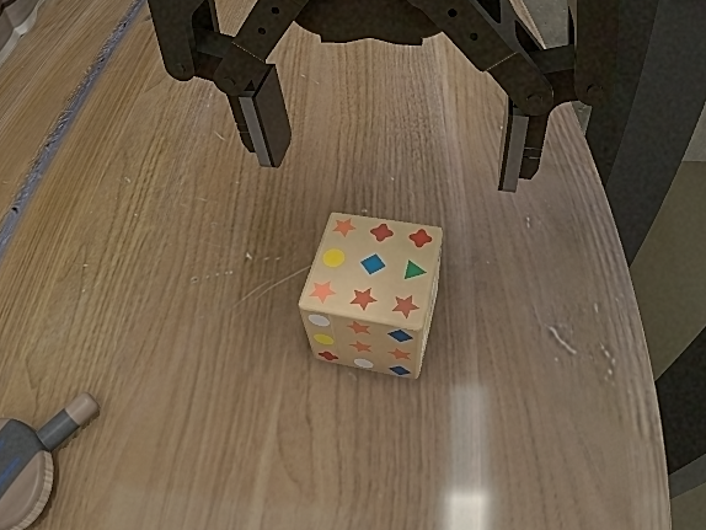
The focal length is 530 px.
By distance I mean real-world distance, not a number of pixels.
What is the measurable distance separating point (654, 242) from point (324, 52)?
49.58 inches

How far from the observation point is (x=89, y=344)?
29.5cm

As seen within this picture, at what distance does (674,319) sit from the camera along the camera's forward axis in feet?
3.930

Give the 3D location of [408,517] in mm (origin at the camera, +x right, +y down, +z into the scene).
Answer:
(29, 118, 229)

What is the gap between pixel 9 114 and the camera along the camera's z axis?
46.9 centimetres

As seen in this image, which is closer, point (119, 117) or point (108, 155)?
point (108, 155)

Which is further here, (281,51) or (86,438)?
(281,51)

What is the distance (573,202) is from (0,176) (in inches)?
18.99

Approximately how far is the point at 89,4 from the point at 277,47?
0.375 m

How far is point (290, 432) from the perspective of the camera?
25.8 cm

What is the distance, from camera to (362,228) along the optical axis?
0.257m

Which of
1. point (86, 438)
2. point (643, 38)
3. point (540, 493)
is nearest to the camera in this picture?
point (540, 493)

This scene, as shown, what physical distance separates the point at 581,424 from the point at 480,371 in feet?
0.202

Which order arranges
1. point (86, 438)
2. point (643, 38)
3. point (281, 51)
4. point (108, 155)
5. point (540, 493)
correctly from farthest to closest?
1. point (643, 38)
2. point (281, 51)
3. point (108, 155)
4. point (86, 438)
5. point (540, 493)

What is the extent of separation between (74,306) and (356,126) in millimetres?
243

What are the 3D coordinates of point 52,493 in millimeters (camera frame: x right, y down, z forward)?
(-162, 131, 239)

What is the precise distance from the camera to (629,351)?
0.872 ft

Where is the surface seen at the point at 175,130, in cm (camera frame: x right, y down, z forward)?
(-14.7, -11.2, 41.0)

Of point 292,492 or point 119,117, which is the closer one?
point 292,492

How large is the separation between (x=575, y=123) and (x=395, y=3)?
11.45 inches

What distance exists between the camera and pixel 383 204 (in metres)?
0.341

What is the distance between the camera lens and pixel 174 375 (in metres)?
0.280

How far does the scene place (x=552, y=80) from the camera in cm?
14.6
